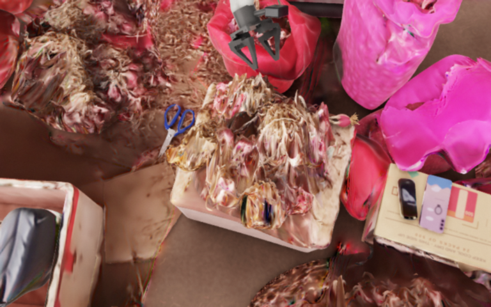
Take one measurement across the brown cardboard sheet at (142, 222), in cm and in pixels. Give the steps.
True size ≈ 30.2 cm
Endpoints: (138, 170), (145, 260)
Size in pixels = √((145 − 138)² + (260 − 170)²) = 90 px
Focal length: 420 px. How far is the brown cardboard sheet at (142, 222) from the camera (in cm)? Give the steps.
Distance from the camera = focal length × true size / size in pixels = 420 × 30.2 / 90 = 140.9 cm
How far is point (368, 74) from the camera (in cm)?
129.0
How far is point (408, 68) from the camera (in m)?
1.178
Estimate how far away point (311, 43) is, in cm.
136.3
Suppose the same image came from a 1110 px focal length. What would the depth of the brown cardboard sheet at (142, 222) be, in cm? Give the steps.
Distance from the camera = focal length × true size / size in pixels = 1110 × 30.2 / 90 = 372.5 cm
